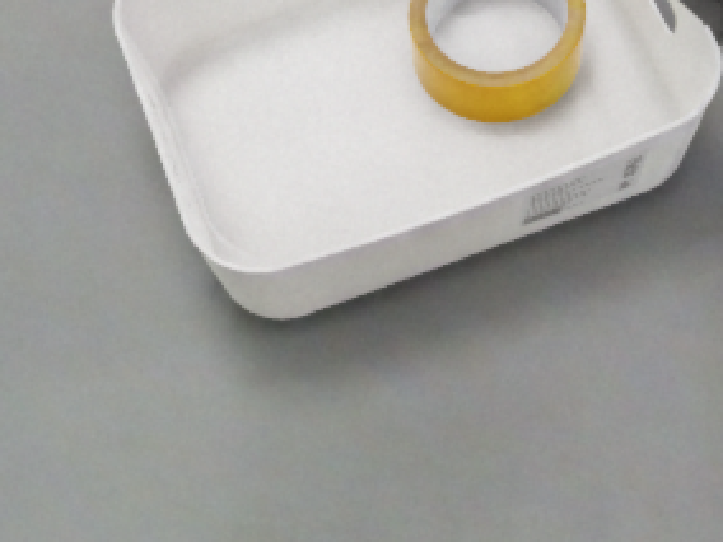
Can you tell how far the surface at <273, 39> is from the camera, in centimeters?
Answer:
88.2 centimetres, roughly.
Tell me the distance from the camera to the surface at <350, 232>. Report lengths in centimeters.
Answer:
About 82.9 centimetres from the camera.
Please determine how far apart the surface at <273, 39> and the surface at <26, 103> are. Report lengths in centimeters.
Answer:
Around 14.9 centimetres.
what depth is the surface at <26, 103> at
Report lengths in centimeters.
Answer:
I'd estimate 88.3 centimetres.
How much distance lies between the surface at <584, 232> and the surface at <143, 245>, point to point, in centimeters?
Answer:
Looks like 23.9 centimetres.
